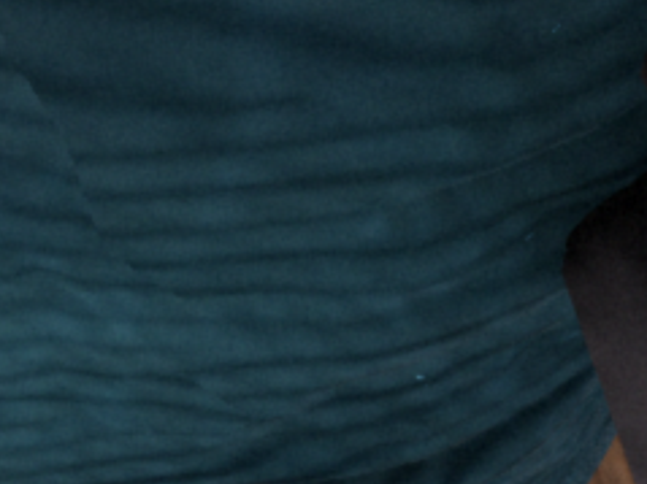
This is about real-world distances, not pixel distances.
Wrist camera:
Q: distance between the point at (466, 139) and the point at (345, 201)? around 0.3 inches
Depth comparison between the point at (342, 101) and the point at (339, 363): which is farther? the point at (339, 363)
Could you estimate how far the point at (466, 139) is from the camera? around 2.6 inches
